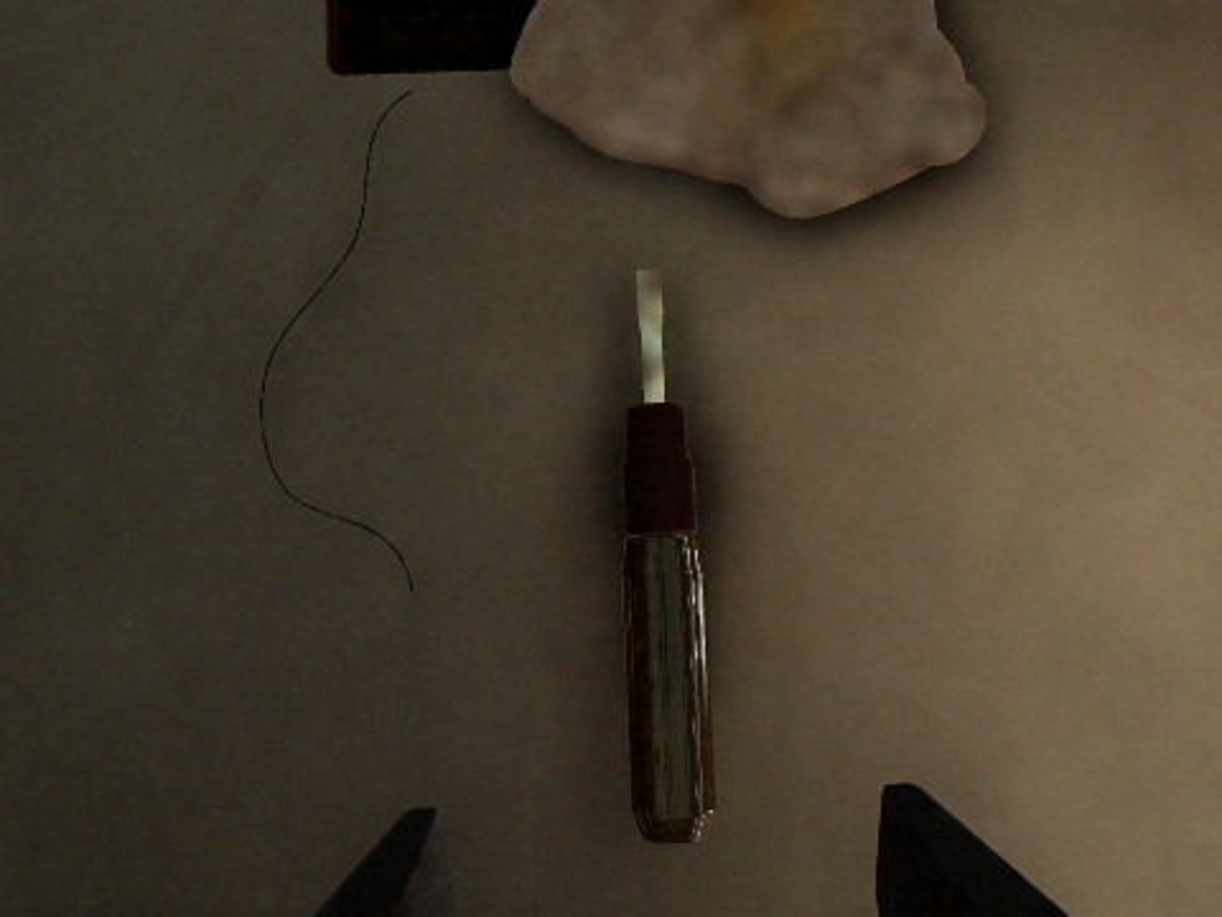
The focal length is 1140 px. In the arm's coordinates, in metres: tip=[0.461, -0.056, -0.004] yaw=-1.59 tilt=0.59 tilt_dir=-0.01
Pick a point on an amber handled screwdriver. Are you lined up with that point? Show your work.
Amber handled screwdriver: at (647, 485)
Spot straight below the gripper: (656, 764)
Offset right in the image: about 0.000 m
Offset up in the image: about 0.041 m
Image right, in the arm's axes = (cos(yaw), sin(yaw)) = (cos(-1.59), sin(-1.59)) = (-0.019, -1.000)
Image up, in the arm's axes = (-sin(yaw), cos(yaw)) = (1.000, -0.019)
Move = offset right * image right + offset up * image up = 0.000 * (-0.019, -1.000) + 0.041 * (1.000, -0.019) = (0.041, -0.001) m
New position = tip + move = (0.461, -0.056) + (0.041, -0.001) = (0.502, -0.057) m
Length of the move = sqrt(0.041^2 + (-0.001)^2) = 0.041 m
Lined up (within 0.02 m)? 0.041 >= 0.02, so no
